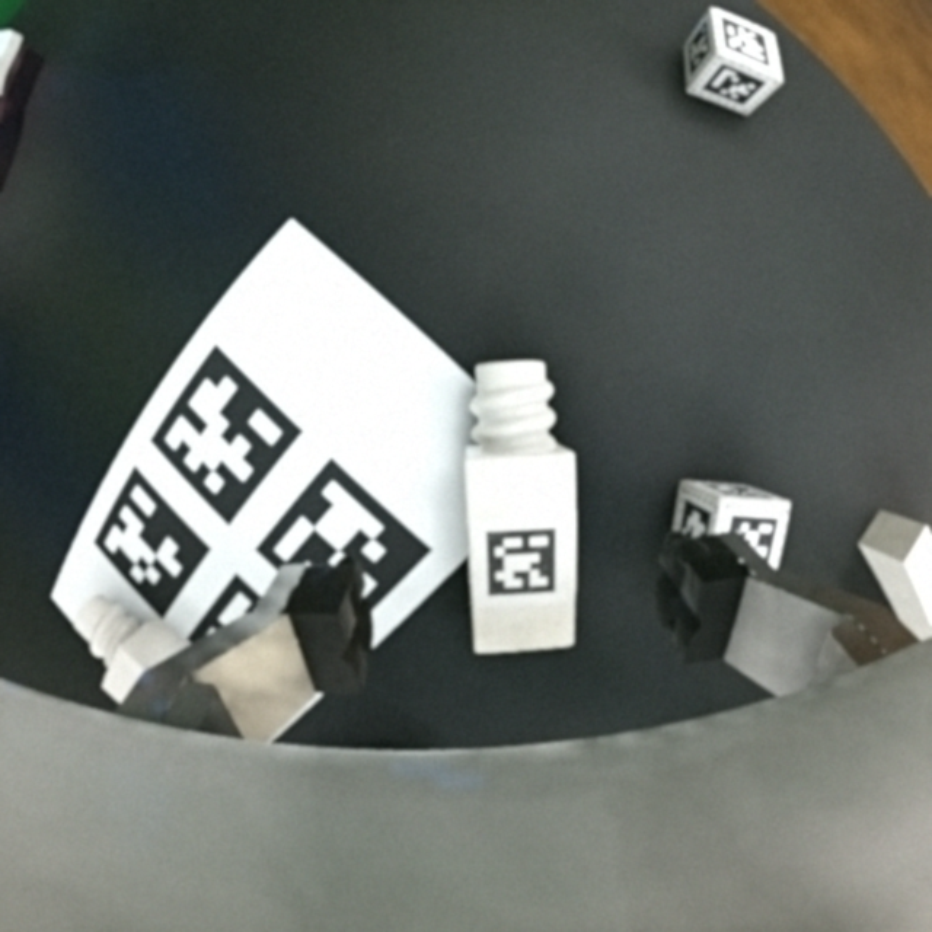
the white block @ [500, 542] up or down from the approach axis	Down
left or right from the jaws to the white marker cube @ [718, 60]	Right
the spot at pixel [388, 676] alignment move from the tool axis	Left 0.039 meters and down 0.085 meters
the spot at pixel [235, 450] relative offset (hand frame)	Left 0.092 meters, up 0.001 meters and forward 0.076 meters
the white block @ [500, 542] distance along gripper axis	0.042 meters
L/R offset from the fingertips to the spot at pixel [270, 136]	Left 0.083 meters
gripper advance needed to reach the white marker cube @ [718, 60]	0.080 meters
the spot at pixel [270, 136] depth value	0.139 meters
